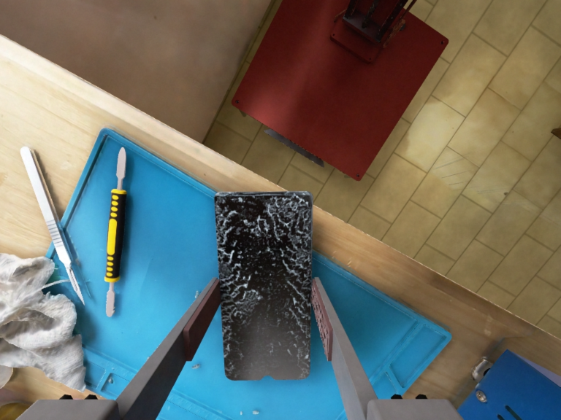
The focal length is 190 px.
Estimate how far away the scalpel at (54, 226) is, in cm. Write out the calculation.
True span ≈ 14.0 cm
Endpoints: (25, 146), (82, 302)
Span in the image = √((82 - 25)² + (302 - 146)²) = 166 px
Depth = focal length × true span / span in the image = 190 × 14.0 / 166 = 16.0 cm
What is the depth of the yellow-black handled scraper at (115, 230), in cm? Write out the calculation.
True span ≈ 15.3 cm
Endpoints: (108, 317), (123, 147)
Span in the image = √((123 - 108)² + (317 - 147)²) = 171 px
Depth = focal length × true span / span in the image = 190 × 15.3 / 171 = 17.0 cm
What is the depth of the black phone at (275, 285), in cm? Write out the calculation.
True span ≈ 7.2 cm
Endpoints: (220, 286), (311, 285)
Span in the image = √((311 - 220)² + (286 - 285)²) = 91 px
Depth = focal length × true span / span in the image = 190 × 7.2 / 91 = 15.0 cm
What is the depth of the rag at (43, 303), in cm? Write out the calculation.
True span ≈ 10.9 cm
Endpoints: (43, 256), (43, 371)
Span in the image = 371 - 256 = 115 px
Depth = focal length × true span / span in the image = 190 × 10.9 / 115 = 18.0 cm
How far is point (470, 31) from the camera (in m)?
0.880
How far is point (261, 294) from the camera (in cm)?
15.1
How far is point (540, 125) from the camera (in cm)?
93.9
